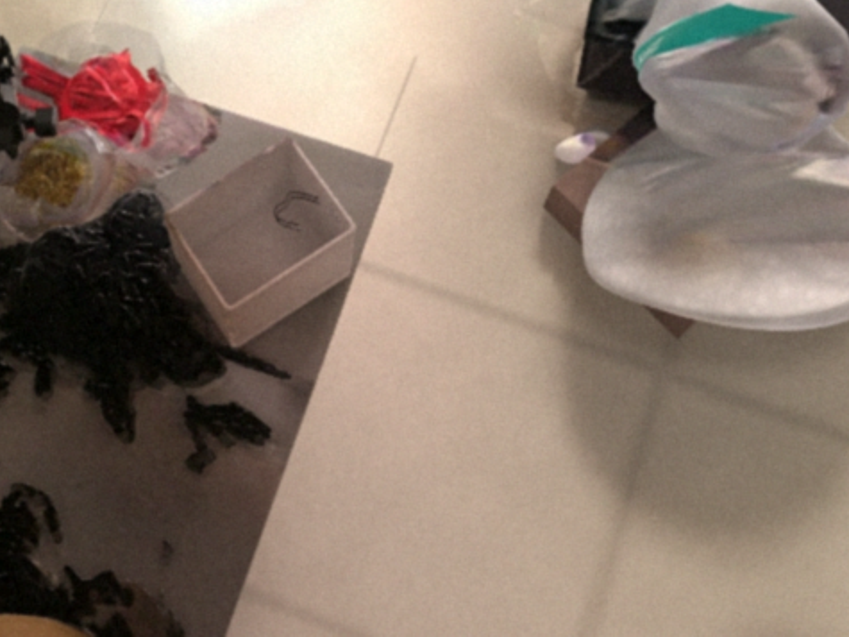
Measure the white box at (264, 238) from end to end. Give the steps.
Actual size ≈ 31.2 cm
Edge pixels: (192, 286), (332, 194)
Apparent size = sqrt((332 - 192)^2 + (286 - 194)^2) = 168 px
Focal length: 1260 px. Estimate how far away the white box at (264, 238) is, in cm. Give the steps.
Distance = focal length * actual size / apparent size = 1260 * 31.2 / 168 = 234.0 cm
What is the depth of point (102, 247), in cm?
234.5
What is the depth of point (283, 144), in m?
2.242
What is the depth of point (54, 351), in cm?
232.7
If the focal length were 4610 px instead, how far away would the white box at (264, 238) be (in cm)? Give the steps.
Distance = focal length * actual size / apparent size = 4610 * 31.2 / 168 = 856.1 cm
